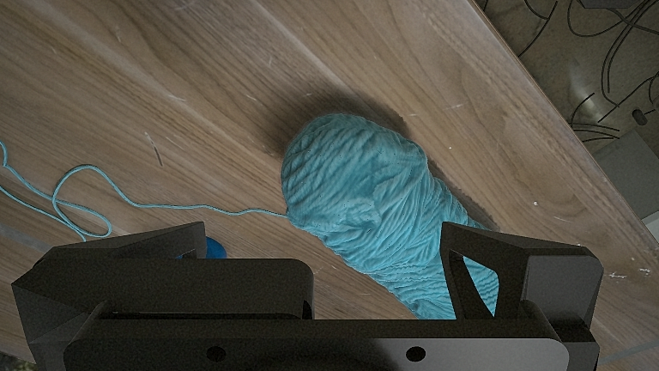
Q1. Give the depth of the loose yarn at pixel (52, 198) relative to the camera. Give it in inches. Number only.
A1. 17.6

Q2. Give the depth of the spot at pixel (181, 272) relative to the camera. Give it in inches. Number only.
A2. 4.5

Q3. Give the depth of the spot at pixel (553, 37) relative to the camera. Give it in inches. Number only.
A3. 49.8

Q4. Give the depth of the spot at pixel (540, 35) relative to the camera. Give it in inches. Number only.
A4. 49.6

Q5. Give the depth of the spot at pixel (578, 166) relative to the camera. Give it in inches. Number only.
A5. 17.0

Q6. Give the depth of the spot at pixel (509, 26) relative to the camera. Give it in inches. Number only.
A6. 48.9

